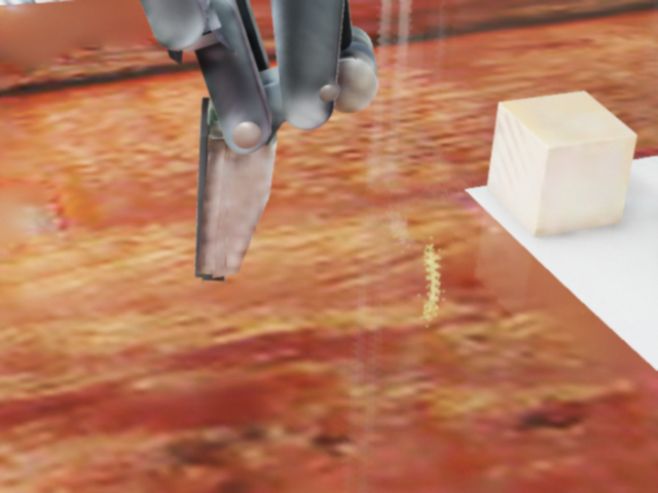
How far would I have to move to get from the spot at pixel (447, 157) to the spot at pixel (351, 302) in a straight line?
A) 0.183 meters B) 0.092 meters
B) 0.092 meters

Next, the distance between the wooden block at pixel (541, 161) and the spot at pixel (63, 155).
A) 0.145 meters B) 0.242 meters
A) 0.145 meters

does the wooden block at pixel (541, 161) exceed 0.3 meters in distance from the camera
A) No B) Yes
B) Yes

Please tell me the depth of the spot at pixel (116, 47) as seen from the camera.
A) 0.579 meters B) 0.380 meters
A) 0.579 meters

depth check: the spot at pixel (61, 244) vs the spot at pixel (428, 107), which is farther
A) the spot at pixel (61, 244) B) the spot at pixel (428, 107)
B) the spot at pixel (428, 107)

Which of the spot at pixel (214, 296) and the spot at pixel (447, 157) is at the greater distance from the camera?
A) the spot at pixel (447, 157) B) the spot at pixel (214, 296)
A) the spot at pixel (447, 157)

